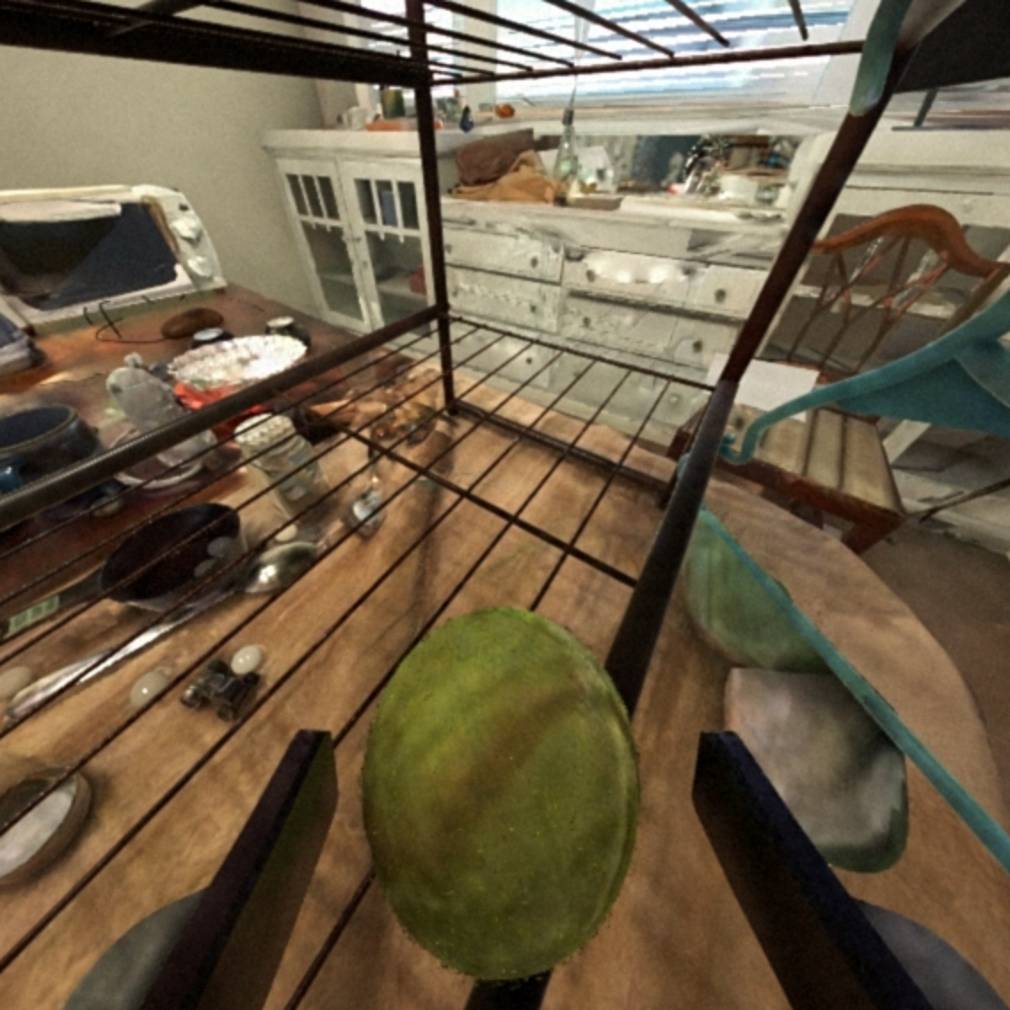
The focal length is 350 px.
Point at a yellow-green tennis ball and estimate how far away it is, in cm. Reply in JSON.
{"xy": [532, 761], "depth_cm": 6.1}
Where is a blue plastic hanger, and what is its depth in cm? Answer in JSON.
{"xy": [984, 400], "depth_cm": 8.2}
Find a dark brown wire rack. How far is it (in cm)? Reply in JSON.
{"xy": [15, 20], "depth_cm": 13.0}
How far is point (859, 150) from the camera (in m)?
0.173
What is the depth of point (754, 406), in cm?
106.3
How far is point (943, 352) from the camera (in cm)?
8.7
